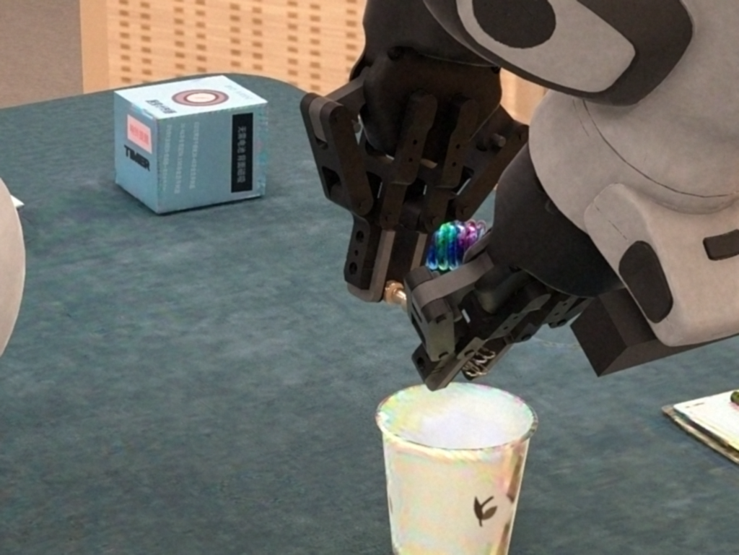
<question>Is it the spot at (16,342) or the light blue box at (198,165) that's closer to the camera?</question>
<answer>the spot at (16,342)</answer>
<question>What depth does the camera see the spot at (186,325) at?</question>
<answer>about 143.2 cm</answer>
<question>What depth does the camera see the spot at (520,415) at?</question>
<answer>about 113.0 cm</answer>
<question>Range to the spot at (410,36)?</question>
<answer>about 108.0 cm</answer>
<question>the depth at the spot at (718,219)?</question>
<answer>about 93.6 cm</answer>
